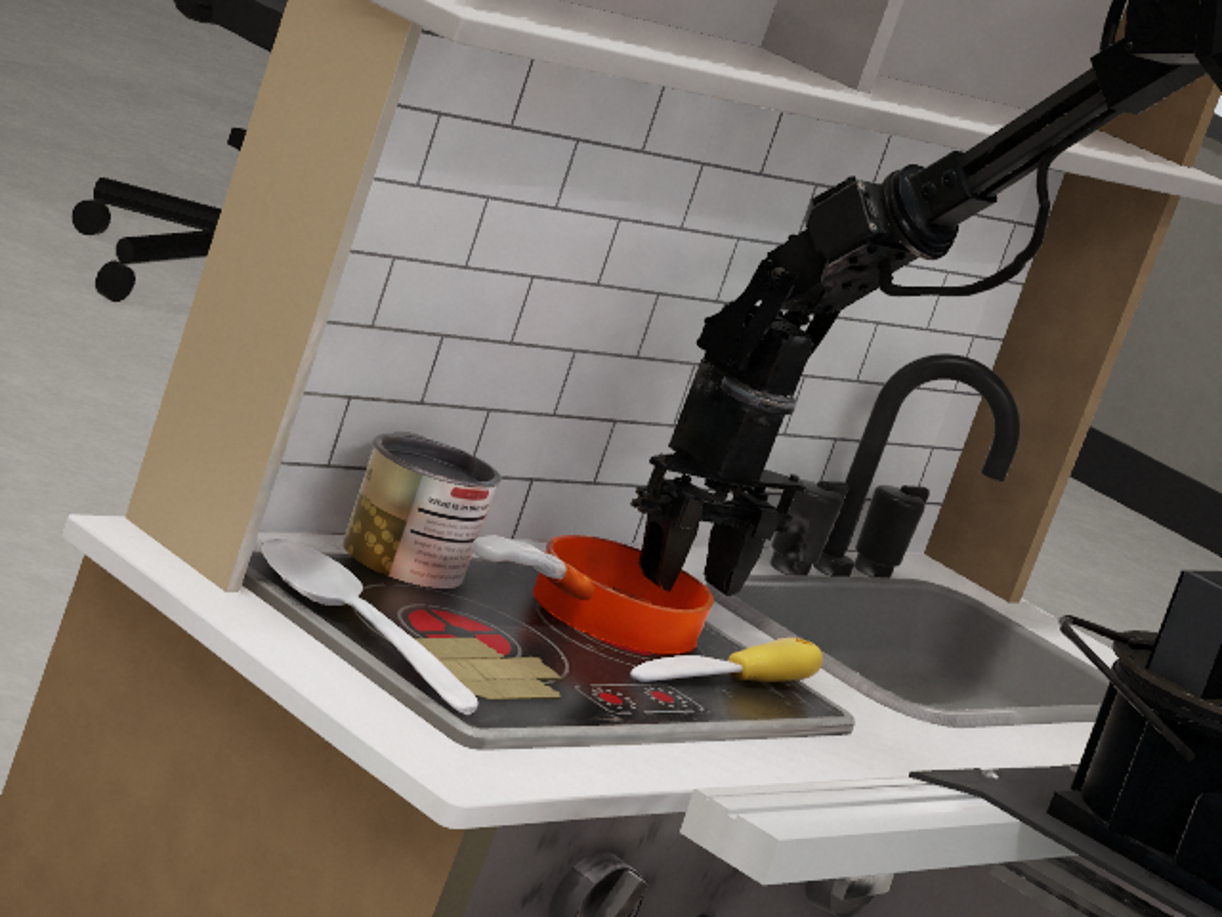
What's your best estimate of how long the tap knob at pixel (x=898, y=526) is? 0.05 m
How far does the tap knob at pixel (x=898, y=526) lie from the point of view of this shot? 1.73 m
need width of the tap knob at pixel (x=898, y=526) 0.03 m
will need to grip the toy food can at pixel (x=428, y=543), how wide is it 0.06 m
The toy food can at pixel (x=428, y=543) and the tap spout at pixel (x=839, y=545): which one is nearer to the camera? The toy food can
